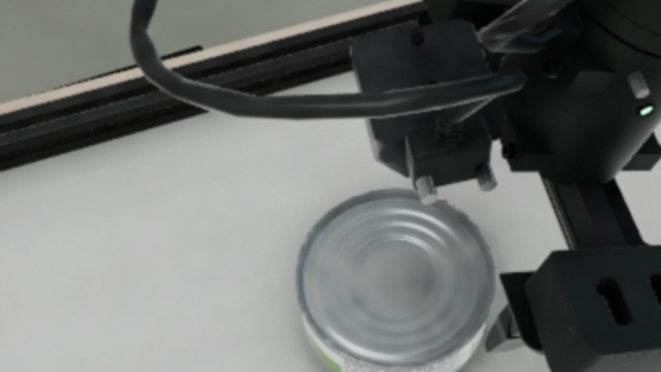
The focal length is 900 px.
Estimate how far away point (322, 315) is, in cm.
37.2
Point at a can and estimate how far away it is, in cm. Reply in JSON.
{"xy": [387, 281], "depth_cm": 38.6}
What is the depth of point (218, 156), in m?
0.46
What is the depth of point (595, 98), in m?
0.28
